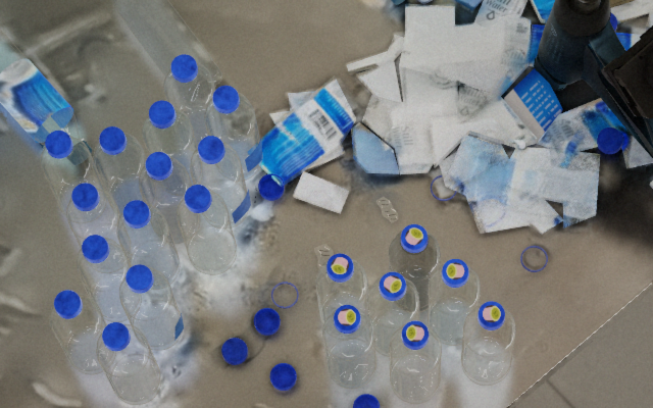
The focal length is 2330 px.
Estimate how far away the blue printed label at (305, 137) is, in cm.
281.7
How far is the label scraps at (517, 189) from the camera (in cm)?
263.1
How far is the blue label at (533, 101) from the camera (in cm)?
274.1
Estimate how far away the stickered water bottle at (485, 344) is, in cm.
246.4
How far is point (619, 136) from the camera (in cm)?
265.6
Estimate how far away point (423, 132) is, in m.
2.673
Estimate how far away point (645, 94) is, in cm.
244.2
